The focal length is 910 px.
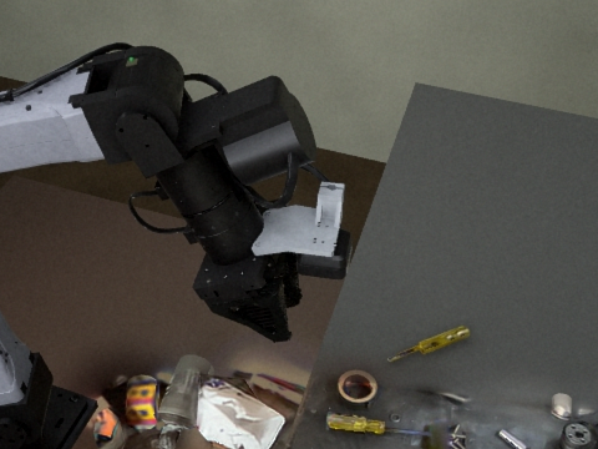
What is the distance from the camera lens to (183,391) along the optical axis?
2.271 metres

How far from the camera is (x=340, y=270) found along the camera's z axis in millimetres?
735

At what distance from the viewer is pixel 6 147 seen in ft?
2.251

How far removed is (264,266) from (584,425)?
0.499m

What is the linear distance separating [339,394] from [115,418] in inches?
48.90

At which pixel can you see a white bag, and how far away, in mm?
(232,408), 2243 mm

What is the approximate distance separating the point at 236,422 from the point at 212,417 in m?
0.061

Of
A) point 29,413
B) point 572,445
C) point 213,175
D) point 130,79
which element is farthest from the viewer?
point 572,445

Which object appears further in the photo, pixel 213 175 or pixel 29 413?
pixel 29 413

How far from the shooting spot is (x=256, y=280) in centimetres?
73.3

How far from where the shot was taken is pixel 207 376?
89.58 inches

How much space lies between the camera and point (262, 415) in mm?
2246

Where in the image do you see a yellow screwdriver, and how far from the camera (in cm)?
[429,343], 114.2 cm

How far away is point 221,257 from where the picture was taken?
756 mm

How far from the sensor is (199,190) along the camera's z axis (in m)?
0.717

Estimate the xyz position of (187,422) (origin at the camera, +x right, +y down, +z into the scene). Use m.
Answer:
(-0.281, 0.497, 2.278)

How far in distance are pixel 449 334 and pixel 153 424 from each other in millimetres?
1314

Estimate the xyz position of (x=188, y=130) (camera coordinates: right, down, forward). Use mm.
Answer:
(-85, -72, 696)

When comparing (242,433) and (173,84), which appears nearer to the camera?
(173,84)
